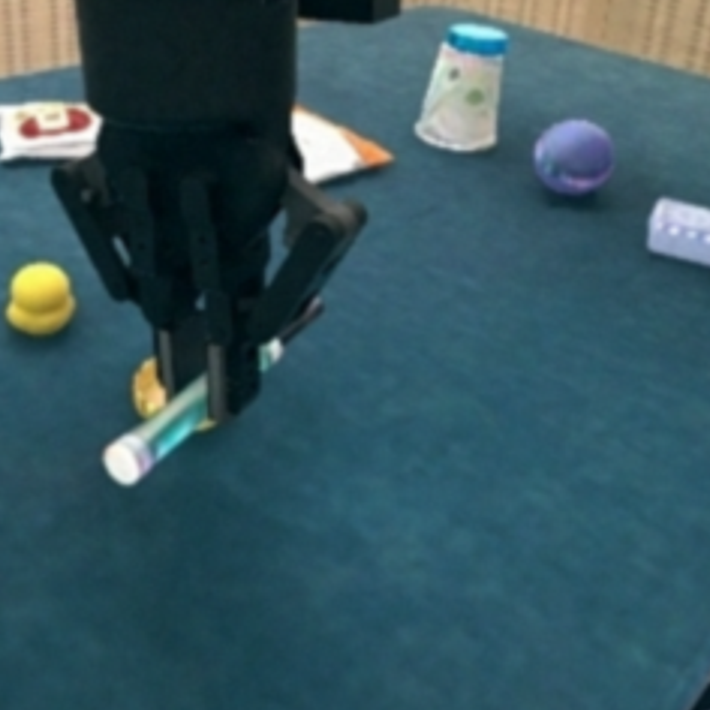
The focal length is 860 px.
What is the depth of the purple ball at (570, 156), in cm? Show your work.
Physical size ≈ 5.5 cm
Edge pixels: (536, 156), (613, 156)
Size in pixels = 613 - 536 = 77 px
Depth = focal length · physical size / size in pixels = 860 · 5.5 / 77 = 61.4 cm
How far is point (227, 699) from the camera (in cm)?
28.2
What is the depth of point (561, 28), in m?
1.499
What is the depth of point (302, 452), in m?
0.389
